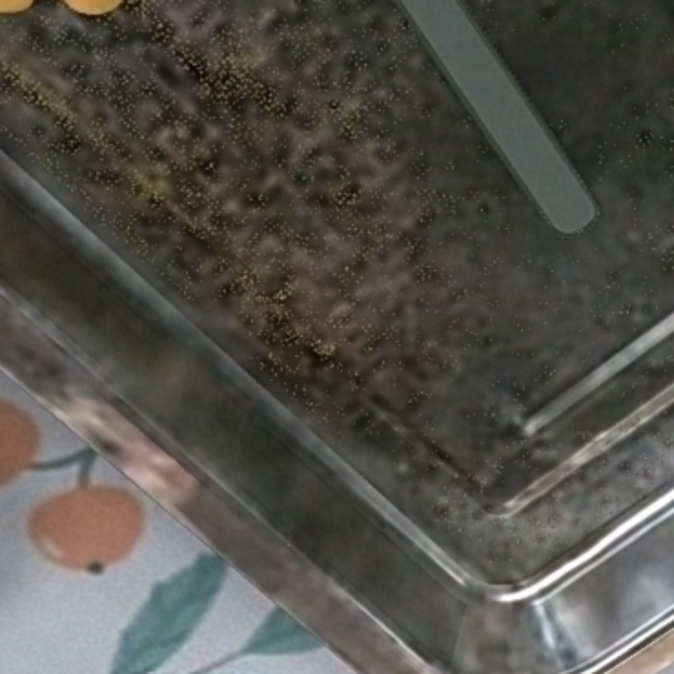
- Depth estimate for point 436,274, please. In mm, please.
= 286
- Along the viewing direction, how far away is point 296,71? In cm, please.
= 26.5
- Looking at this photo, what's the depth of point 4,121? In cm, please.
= 26.7
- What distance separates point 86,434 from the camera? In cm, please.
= 28.2
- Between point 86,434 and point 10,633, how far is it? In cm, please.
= 7.0
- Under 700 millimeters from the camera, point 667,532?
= yes
